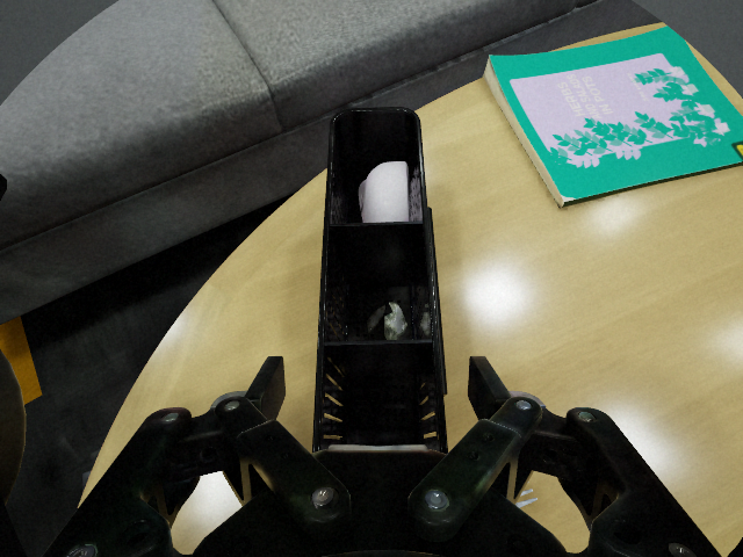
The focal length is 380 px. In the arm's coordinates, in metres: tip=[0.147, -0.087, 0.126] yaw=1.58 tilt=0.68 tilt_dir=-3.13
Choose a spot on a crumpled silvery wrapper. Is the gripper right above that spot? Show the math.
Crumpled silvery wrapper: at (394, 330)
Going straight down, the gripper lands at: (374, 387)
Error right in the image ≈ 0.014 m
Error up in the image ≈ 0.042 m
Image right, in the arm's axes = (cos(yaw), sin(yaw)) = (cos(1.58), sin(1.58)) = (-0.009, 1.000)
Image up, in the arm's axes = (-sin(yaw), cos(yaw)) = (-1.000, -0.009)
Move = error right * image right + error up * image up = 0.014 * (-0.009, 1.000) + 0.042 * (-1.000, -0.009) = (-0.042, 0.014) m
Target = tip + move = (0.147, -0.087) + (-0.042, 0.014) = (0.105, -0.073) m
Length of the move = sqrt((-0.042)^2 + 0.014^2) = 0.044 m
Lined up (within 0.02 m)? 0.044 >= 0.02, so no
